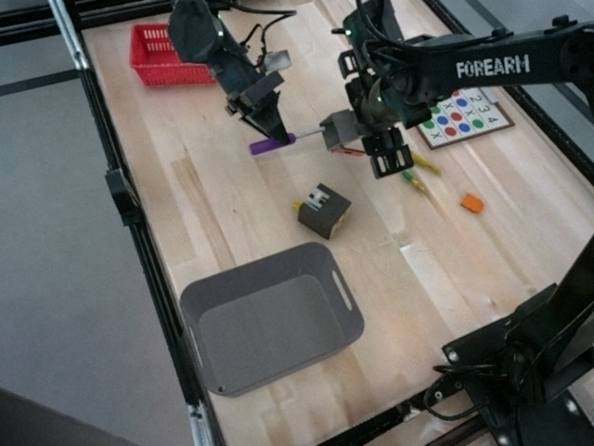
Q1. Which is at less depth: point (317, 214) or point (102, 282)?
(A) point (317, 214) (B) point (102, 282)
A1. (A)

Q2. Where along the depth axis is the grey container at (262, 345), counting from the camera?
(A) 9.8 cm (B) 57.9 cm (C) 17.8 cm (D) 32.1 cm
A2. (B)

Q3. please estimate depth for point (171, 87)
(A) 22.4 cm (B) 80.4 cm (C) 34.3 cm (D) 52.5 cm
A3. (B)

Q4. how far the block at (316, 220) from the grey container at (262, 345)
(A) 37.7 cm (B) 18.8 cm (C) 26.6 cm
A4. (B)

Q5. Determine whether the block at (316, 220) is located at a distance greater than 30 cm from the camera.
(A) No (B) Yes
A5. (B)

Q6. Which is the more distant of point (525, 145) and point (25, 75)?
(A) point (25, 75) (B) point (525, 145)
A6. (A)

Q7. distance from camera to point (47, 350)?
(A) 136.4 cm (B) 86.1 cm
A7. (A)

